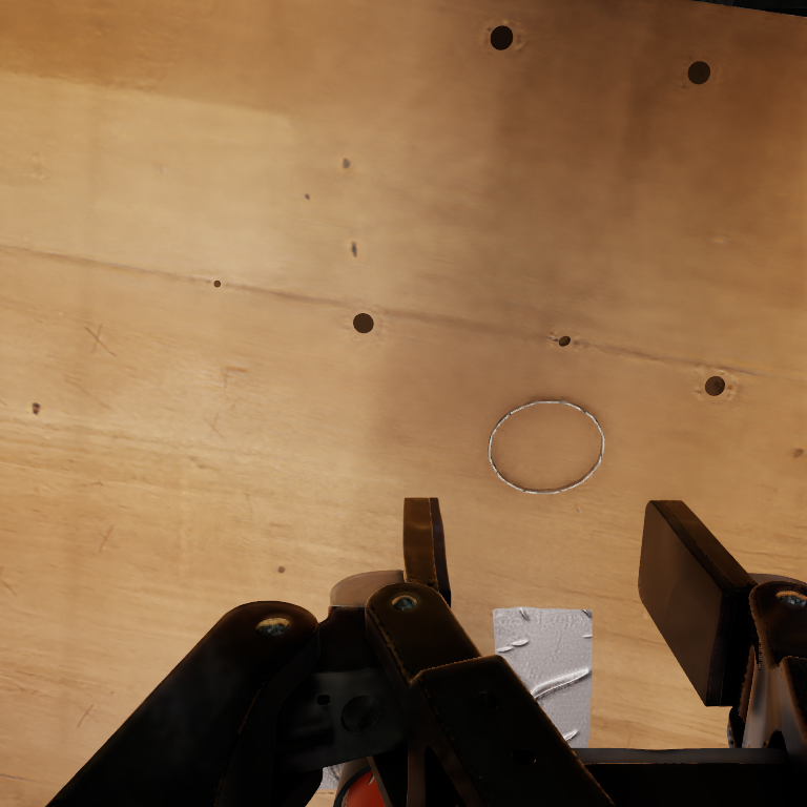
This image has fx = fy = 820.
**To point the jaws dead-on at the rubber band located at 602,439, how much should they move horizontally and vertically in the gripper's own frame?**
Right: 6.9 centimetres, then down: 4.9 centimetres.

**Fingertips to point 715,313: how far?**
Approximately 22.7 centimetres.

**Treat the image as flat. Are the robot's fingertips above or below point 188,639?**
Above.

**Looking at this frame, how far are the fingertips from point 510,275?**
Approximately 21.0 centimetres.

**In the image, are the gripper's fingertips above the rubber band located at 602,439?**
No.

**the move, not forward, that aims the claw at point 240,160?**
Left: 9.2 centimetres, then up: 7.2 centimetres.

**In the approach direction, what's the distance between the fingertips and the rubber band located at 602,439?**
Approximately 19.7 centimetres.

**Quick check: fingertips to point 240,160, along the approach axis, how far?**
Approximately 22.3 centimetres.

